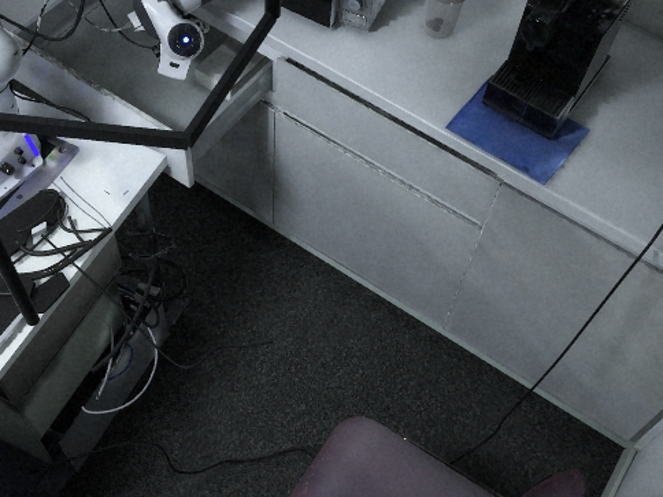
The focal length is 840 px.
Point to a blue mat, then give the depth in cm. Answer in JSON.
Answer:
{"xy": [504, 145], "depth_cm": 177.1}

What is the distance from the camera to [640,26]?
1995 mm

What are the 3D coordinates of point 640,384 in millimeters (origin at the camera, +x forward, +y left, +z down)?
(2018, -754, 331)

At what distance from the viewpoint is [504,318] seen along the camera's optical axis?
85.16 inches

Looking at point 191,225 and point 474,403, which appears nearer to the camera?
point 474,403

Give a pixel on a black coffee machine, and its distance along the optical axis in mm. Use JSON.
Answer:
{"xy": [551, 66], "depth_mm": 1744}

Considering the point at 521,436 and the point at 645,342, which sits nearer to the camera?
the point at 645,342

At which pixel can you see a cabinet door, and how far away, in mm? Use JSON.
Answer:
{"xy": [429, 253], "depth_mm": 2161}

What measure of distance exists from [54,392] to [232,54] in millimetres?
916

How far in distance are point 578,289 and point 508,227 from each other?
0.216 m

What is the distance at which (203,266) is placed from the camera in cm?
260.6

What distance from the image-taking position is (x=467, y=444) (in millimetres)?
2357

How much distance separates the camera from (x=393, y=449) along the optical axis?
1.814 metres

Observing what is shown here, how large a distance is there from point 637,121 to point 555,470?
103.3 centimetres

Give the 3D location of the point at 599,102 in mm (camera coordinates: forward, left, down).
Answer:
(1867, -604, -330)

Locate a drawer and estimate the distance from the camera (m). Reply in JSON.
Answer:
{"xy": [388, 137], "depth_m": 1.921}

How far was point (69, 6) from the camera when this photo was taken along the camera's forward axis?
2126 mm

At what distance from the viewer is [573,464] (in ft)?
7.694

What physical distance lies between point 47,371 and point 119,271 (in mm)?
618

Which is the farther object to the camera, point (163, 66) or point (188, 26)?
point (163, 66)

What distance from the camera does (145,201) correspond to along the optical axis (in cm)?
199.8
